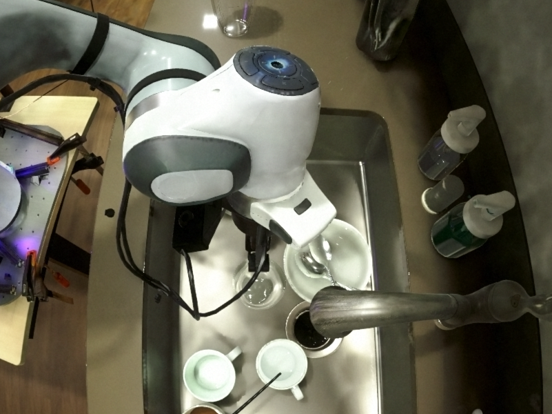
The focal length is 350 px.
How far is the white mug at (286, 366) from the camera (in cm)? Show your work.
True span ~ 8.9 cm
Opposite edges: (258, 353), (305, 375)
Span in pixels = sqrt((305 - 258)**2 + (375 - 353)**2) = 52 px
Distance from the camera = focal length * true span / span in pixels = 350 * 8.9 / 52 = 59.9 cm
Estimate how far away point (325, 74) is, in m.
0.609
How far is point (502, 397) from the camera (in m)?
0.468
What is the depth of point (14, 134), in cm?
68.9
